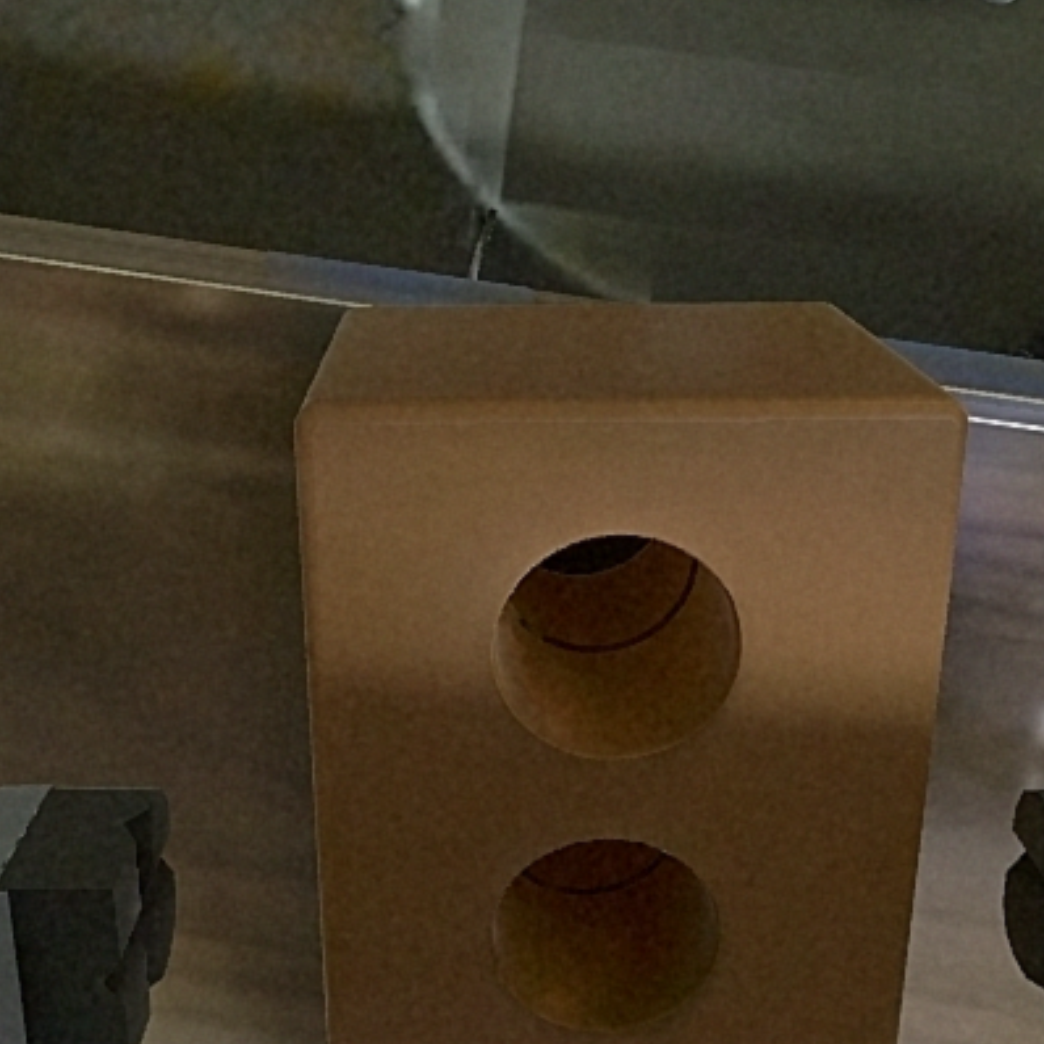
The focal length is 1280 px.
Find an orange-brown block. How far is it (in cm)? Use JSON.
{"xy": [683, 869], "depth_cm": 12.8}
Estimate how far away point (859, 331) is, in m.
0.12
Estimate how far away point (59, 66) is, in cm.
96.0
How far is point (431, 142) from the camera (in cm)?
97.7
